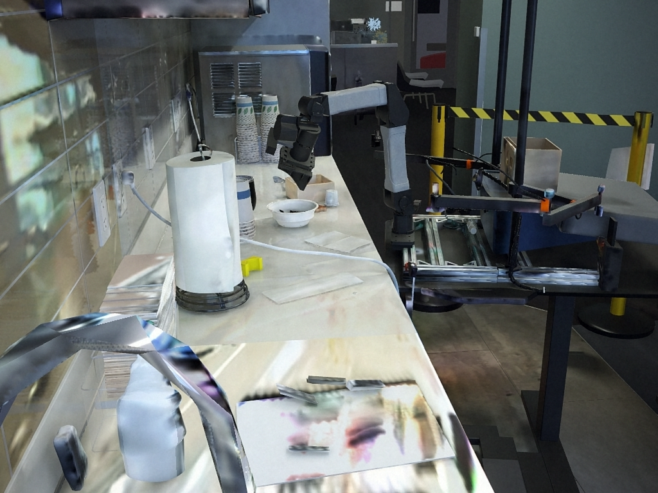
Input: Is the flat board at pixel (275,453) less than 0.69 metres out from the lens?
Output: no
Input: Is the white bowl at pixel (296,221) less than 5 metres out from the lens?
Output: yes
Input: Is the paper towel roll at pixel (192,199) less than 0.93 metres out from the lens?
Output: no
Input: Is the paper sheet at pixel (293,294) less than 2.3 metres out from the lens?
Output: yes
